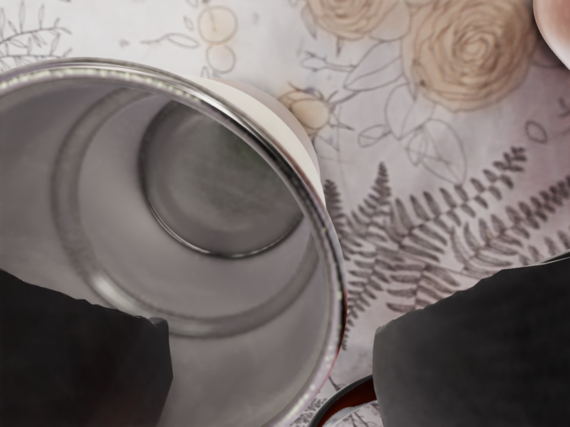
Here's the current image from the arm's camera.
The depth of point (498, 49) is 0.128 m.
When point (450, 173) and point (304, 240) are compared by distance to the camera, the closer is point (304, 240).
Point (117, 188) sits 0.135 m from the camera.
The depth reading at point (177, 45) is 0.136 m.
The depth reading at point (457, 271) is 0.154 m.
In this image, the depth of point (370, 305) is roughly 0.162 m.
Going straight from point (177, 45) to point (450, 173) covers 0.102 m.
